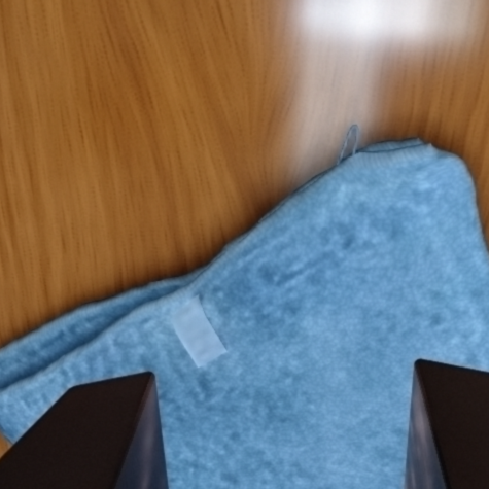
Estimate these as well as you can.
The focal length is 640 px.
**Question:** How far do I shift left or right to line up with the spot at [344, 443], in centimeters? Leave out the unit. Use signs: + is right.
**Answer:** 1.3

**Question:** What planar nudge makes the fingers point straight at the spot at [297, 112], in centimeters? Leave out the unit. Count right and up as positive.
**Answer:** [0.0, 2.7]

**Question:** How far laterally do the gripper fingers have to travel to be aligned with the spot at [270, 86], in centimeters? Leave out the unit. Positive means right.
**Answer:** -0.6

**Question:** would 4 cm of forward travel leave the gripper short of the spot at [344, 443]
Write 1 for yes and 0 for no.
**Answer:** 1

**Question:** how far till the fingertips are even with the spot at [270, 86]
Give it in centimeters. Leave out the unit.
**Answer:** 7.7

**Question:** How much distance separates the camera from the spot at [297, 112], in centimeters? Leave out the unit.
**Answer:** 14.9

